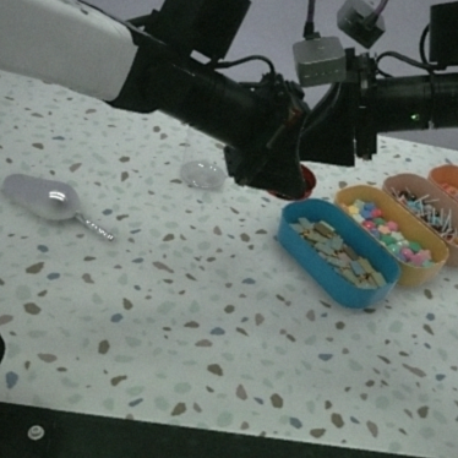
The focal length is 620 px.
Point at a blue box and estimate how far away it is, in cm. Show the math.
Position in the image: (322, 210)
Edge pixels: (287, 203), (383, 298)
Size in pixels = sqrt((383 - 287)**2 + (298 - 203)**2) = 135 px
Physical size ~ 19.7 cm
Depth = focal length * physical size / size in pixels = 620 * 19.7 / 135 = 90.5 cm
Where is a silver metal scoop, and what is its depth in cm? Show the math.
Position in the image: (42, 198)
Edge pixels: (56, 220), (68, 185)
Size in pixels = sqrt((68 - 56)**2 + (220 - 185)**2) = 37 px
Physical size ~ 5.0 cm
Depth = focal length * physical size / size in pixels = 620 * 5.0 / 37 = 83.8 cm
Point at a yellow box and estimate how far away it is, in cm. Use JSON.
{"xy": [439, 250], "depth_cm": 91.2}
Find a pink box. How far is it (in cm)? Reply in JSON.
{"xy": [419, 186], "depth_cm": 104.0}
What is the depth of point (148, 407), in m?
0.649
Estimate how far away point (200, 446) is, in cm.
62.5
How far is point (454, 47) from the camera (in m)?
0.596
